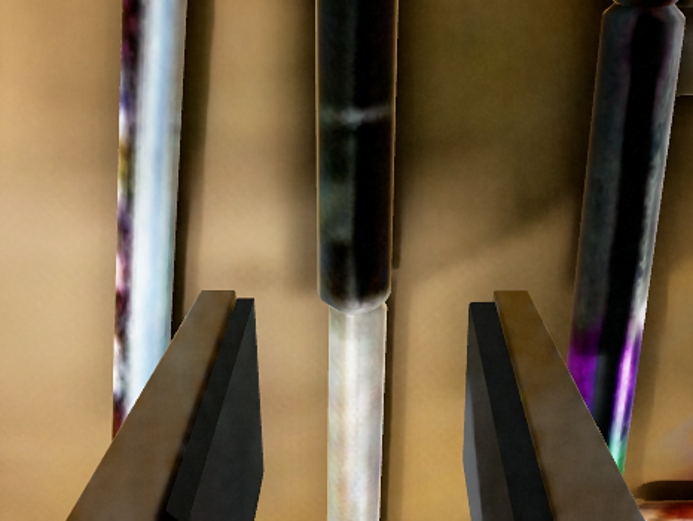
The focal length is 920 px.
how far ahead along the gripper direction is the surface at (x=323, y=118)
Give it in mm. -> 22 mm.
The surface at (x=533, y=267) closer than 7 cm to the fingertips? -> Yes.
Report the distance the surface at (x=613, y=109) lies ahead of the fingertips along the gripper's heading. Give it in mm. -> 17 mm.
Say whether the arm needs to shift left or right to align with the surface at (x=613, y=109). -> Right.
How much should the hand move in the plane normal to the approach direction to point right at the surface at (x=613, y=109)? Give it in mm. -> Right by 32 mm; up by 30 mm.
